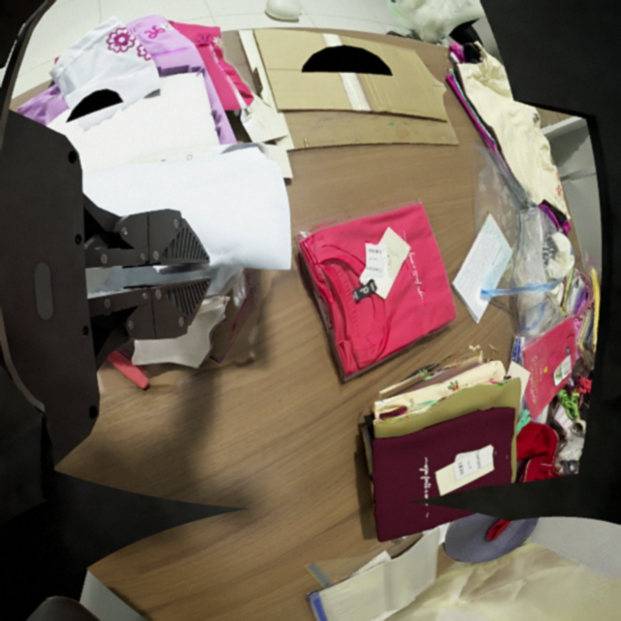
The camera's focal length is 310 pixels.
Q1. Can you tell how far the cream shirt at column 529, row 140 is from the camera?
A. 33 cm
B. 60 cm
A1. B. 60 cm

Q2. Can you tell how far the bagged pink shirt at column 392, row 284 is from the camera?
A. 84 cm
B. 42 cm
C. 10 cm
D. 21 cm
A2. B. 42 cm

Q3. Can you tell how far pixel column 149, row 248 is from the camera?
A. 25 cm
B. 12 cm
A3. B. 12 cm

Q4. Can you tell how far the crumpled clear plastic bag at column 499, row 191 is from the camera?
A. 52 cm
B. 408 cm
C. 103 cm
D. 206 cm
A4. A. 52 cm

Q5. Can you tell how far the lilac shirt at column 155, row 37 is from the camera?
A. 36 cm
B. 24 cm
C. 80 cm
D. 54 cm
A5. B. 24 cm

